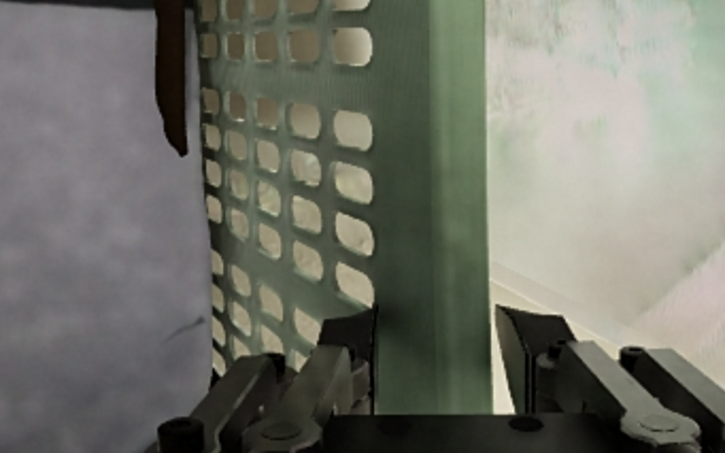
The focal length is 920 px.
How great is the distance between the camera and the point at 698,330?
347 millimetres

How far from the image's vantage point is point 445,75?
19.8 centimetres

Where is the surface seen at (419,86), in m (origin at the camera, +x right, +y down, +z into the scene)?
(0.013, -0.032, 0.207)

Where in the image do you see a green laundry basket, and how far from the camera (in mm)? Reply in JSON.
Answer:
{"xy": [415, 269], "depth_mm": 219}

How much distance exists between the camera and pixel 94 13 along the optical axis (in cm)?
33.6

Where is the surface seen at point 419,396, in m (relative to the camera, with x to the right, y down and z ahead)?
(0.014, 0.041, 0.224)

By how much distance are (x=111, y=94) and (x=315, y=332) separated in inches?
9.48

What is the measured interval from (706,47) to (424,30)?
156 mm

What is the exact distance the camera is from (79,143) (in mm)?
345

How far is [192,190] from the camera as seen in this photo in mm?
347

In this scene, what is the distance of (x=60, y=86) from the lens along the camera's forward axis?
1.113 ft

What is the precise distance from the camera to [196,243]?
0.35m

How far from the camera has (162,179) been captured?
13.76 inches
